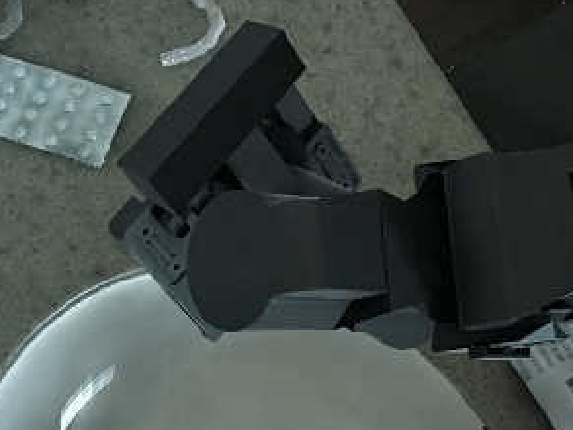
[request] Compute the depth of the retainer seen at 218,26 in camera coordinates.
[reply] 71.2 centimeters
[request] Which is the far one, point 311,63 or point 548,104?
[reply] point 548,104
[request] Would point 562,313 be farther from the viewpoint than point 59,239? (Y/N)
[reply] N
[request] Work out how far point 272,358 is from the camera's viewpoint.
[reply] 77.8 centimeters
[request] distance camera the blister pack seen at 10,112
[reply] 68.7 centimeters
